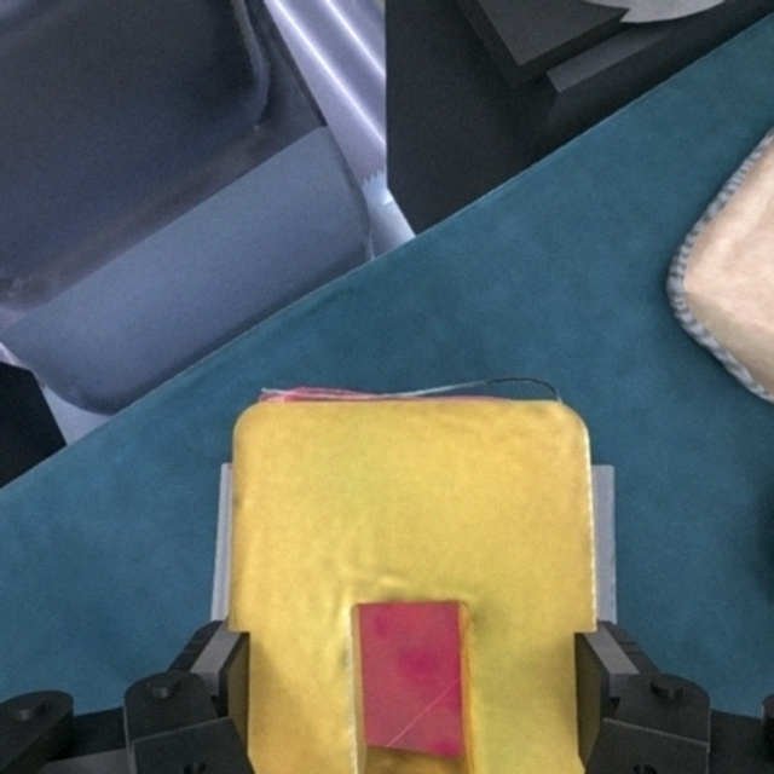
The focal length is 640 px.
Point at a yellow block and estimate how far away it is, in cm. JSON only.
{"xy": [380, 471], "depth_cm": 12.6}
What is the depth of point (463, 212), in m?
0.236
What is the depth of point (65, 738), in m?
0.093
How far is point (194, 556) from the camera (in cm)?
21.7
